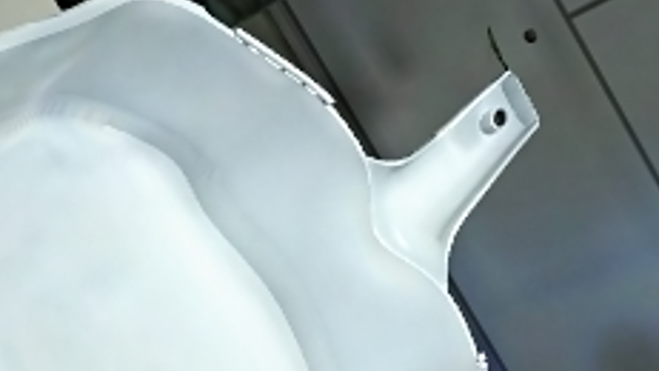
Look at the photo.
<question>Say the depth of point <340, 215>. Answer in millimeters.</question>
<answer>555 millimeters</answer>
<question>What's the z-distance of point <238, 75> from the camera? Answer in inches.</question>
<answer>20.8 inches</answer>
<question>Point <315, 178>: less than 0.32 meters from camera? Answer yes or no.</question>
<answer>no</answer>
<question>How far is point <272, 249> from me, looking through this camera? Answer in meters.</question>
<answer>0.556 meters</answer>
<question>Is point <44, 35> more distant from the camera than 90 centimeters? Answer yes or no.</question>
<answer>no</answer>
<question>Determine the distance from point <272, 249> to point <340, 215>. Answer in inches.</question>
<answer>1.1 inches</answer>
